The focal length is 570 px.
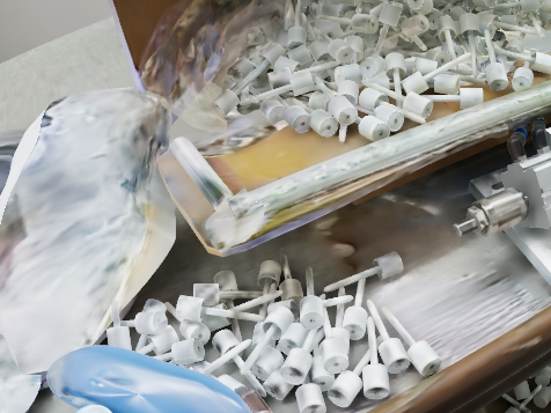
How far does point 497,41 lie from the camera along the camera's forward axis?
0.590m

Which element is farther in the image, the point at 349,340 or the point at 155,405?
the point at 349,340

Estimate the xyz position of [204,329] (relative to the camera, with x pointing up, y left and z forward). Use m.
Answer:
(-0.102, 0.061, 0.474)

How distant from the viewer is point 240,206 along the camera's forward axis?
43.7cm

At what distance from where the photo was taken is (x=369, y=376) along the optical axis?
40.9 centimetres

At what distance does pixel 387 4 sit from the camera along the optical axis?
0.538 metres

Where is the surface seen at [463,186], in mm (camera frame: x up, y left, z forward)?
(23, -199, 587)

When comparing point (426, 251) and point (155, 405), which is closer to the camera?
point (155, 405)

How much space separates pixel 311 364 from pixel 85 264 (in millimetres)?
213

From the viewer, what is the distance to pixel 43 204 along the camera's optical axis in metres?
0.497

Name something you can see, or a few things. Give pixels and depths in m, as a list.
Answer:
- plastic bag [12,267]: 0.493 m
- silver metal fixture [533,197]: 0.444 m

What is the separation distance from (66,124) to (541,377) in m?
0.618

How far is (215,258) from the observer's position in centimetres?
57.2

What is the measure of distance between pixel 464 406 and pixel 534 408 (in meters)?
0.296

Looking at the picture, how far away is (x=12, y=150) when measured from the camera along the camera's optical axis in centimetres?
60.1

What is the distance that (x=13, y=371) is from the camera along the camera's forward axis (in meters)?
0.460

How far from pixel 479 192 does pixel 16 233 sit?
43.1cm
